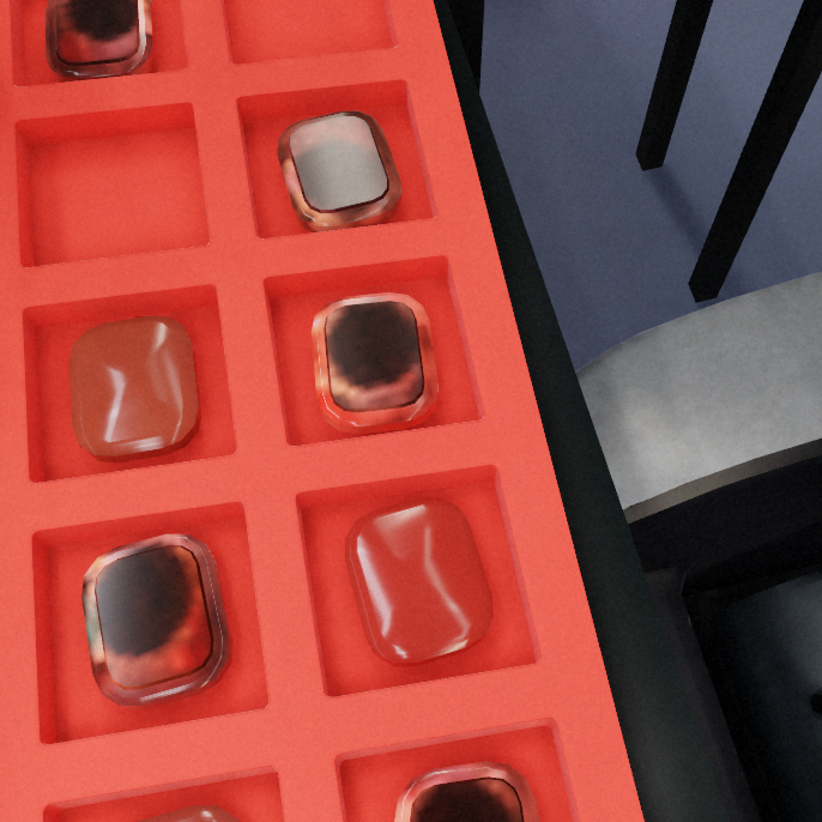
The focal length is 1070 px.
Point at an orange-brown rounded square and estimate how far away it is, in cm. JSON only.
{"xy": [109, 378], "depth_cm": 28.4}
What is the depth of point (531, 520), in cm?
26.9
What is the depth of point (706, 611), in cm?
91.8
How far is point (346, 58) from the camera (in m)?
0.330
